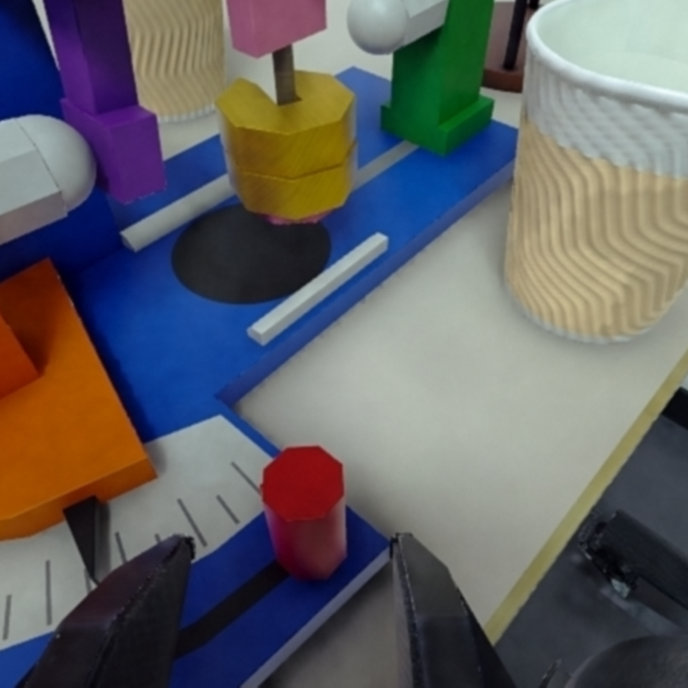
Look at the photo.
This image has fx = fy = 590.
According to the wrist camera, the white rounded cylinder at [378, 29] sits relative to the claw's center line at 3.4 inches up.
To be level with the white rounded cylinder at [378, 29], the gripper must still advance 5.0 inches.
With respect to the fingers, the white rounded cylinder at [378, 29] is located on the right.
